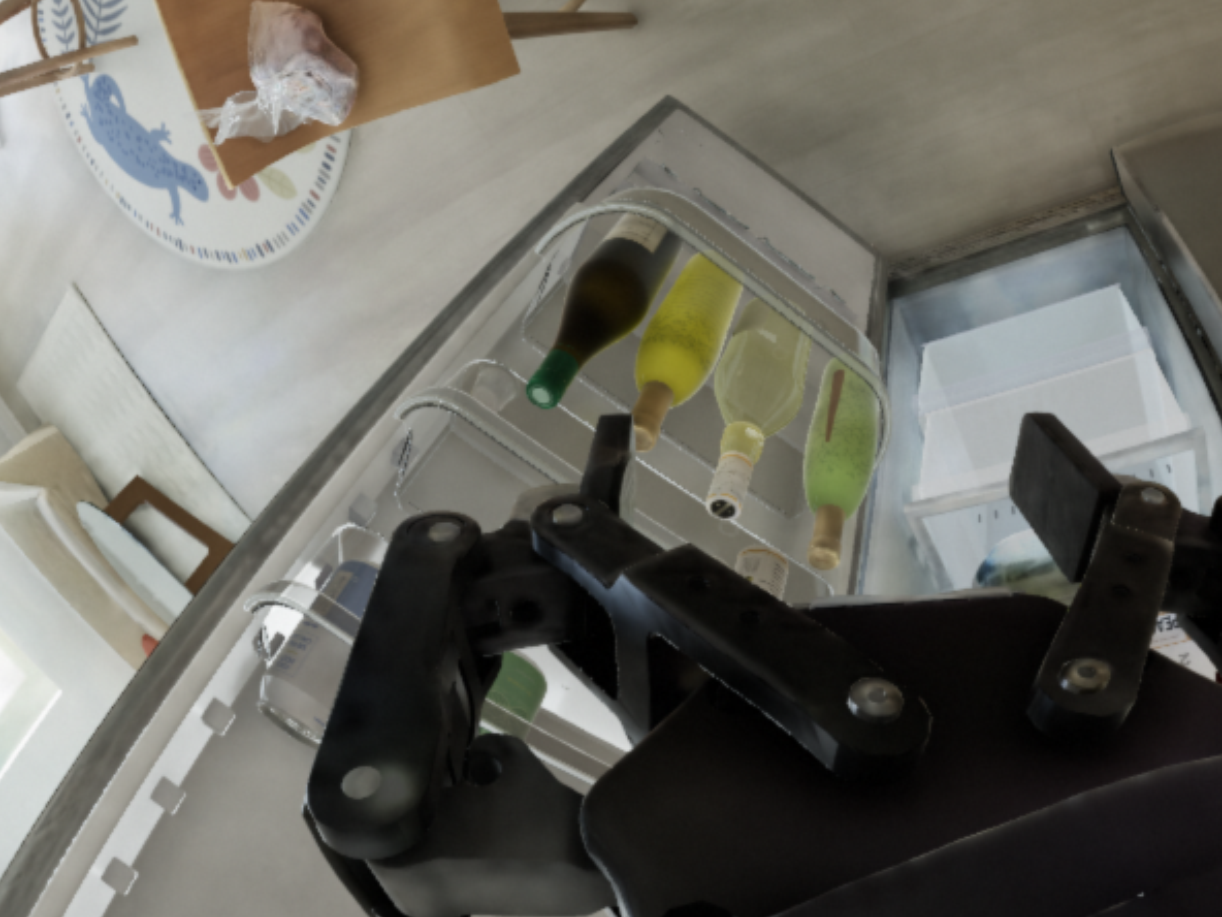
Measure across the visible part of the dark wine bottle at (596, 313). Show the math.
Physical span ≈ 6.3 cm
Endpoints: (565, 293), (627, 334)
Span in the image = √((627 − 565)² + (334 − 293)²) = 74 px
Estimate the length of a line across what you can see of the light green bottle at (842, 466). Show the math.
Physical span ≈ 6.3 cm
Endpoints: (805, 460), (872, 471)
Span in the image = √((872 − 805)² + (471 − 460)²) = 68 px
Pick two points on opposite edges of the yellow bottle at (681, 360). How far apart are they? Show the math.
Physical span ≈ 6.7 cm
Endpoints: (642, 335), (707, 378)
Span in the image = √((707 − 642)² + (378 − 335)²) = 78 px
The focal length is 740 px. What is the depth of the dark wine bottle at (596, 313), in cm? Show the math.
Distance from the camera = focal length × physical span ÷ span in the image = 740 × 6.3 ÷ 74 = 63.0 cm
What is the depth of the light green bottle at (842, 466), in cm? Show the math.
Distance from the camera = focal length × physical span ÷ span in the image = 740 × 6.3 ÷ 68 = 68.6 cm
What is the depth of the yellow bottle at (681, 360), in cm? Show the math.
Distance from the camera = focal length × physical span ÷ span in the image = 740 × 6.7 ÷ 78 = 63.6 cm
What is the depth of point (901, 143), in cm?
126.5
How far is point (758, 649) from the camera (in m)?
0.08
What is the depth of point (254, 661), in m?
0.39
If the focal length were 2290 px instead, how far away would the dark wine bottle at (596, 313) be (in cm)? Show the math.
Distance from the camera = focal length × physical span ÷ span in the image = 2290 × 6.3 ÷ 74 = 195.0 cm
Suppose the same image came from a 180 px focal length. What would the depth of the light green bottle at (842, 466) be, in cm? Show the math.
Distance from the camera = focal length × physical span ÷ span in the image = 180 × 6.3 ÷ 68 = 16.7 cm
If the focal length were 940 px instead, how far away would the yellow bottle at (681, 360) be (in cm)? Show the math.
Distance from the camera = focal length × physical span ÷ span in the image = 940 × 6.7 ÷ 78 = 80.7 cm
